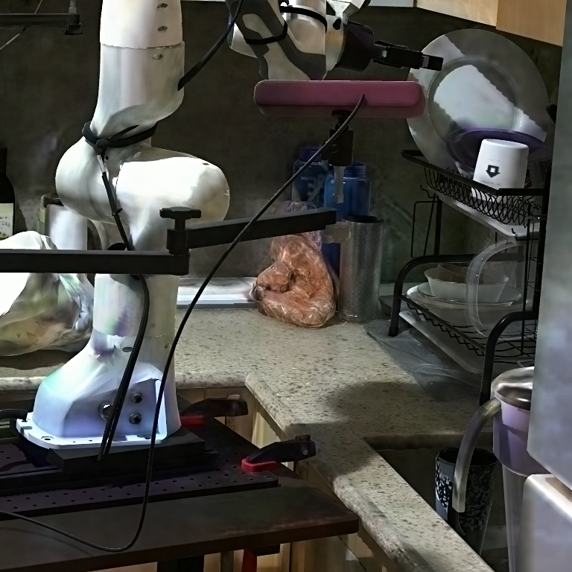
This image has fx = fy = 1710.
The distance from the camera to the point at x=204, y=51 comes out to 3.27m.
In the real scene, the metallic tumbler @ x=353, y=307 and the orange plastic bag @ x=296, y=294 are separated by 0.11m, point to point.
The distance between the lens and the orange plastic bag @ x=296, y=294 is 3.13m.
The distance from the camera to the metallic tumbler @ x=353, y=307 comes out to 3.13m.
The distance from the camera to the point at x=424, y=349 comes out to 2.96m.
